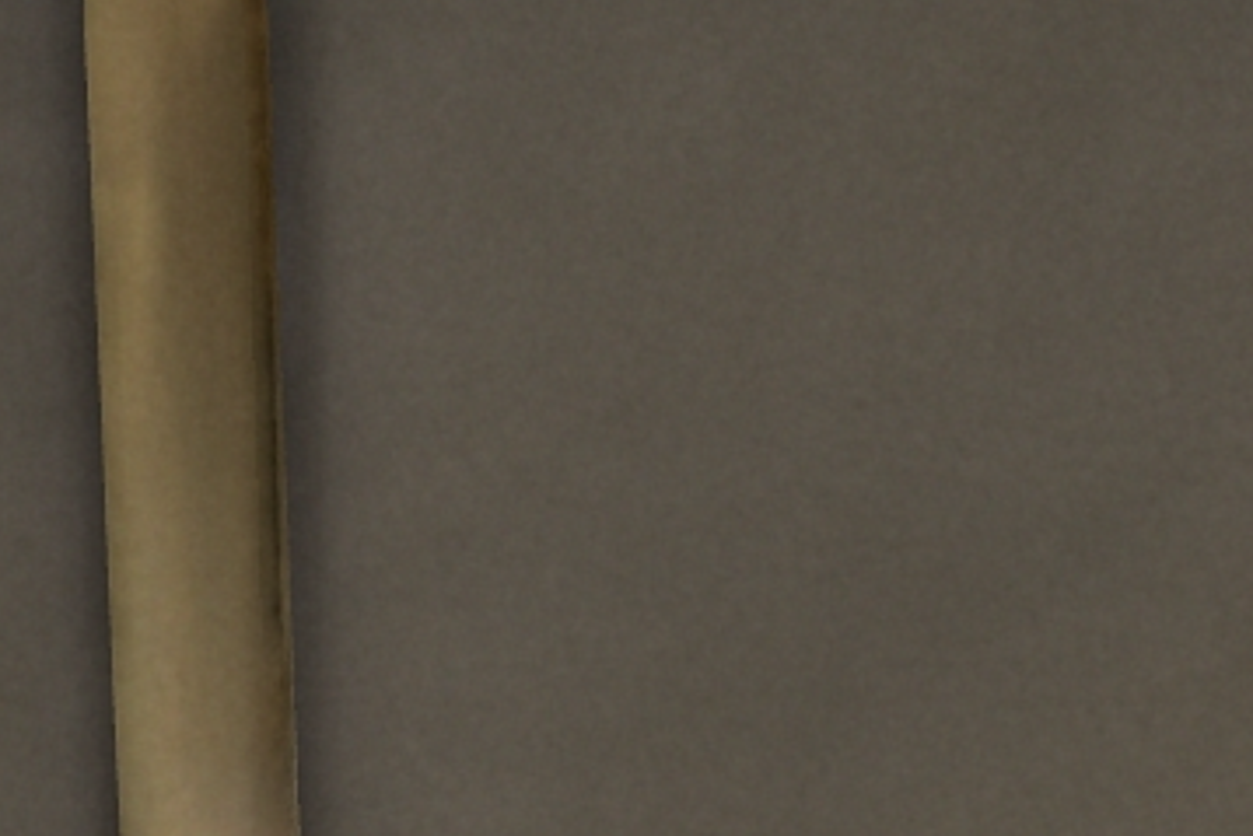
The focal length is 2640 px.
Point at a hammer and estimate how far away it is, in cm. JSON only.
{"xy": [201, 725], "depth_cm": 38.1}
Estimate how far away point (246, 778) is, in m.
0.385
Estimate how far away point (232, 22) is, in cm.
35.5
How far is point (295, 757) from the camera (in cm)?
39.6
